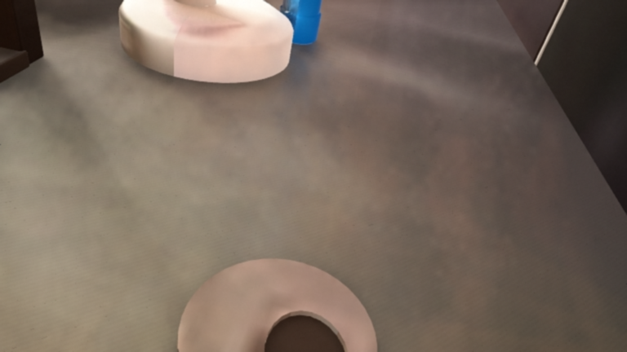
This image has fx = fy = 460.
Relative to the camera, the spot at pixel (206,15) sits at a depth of 10.4in.
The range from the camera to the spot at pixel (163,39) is 9.7in.
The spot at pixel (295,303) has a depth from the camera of 5.6in.
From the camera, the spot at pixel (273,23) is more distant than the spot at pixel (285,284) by 5.2in.
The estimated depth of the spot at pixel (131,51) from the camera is 10.4in.
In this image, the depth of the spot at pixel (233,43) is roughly 9.9in.
